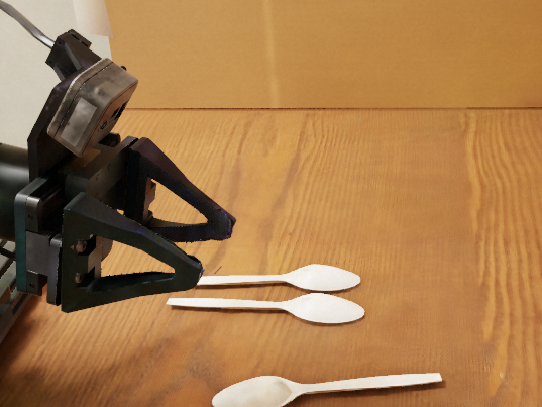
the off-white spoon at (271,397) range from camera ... 602 mm
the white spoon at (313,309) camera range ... 689 mm
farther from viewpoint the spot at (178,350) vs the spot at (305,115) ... The spot at (305,115)
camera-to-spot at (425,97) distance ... 1042 mm
